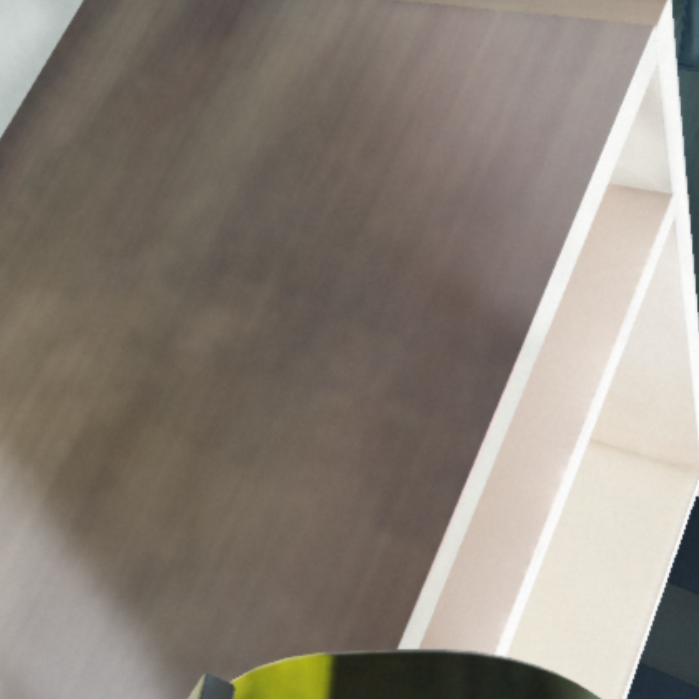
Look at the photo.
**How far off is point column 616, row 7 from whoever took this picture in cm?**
Looks like 34 cm.

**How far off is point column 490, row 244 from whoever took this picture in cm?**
Looks like 32 cm.

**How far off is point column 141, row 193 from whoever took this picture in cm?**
Looks like 39 cm.

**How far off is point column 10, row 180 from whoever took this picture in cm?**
Looks like 43 cm.

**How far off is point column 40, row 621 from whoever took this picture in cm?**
Looks like 32 cm.

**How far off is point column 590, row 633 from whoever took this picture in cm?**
Looks like 74 cm.

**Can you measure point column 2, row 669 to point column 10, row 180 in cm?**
My estimate is 22 cm.

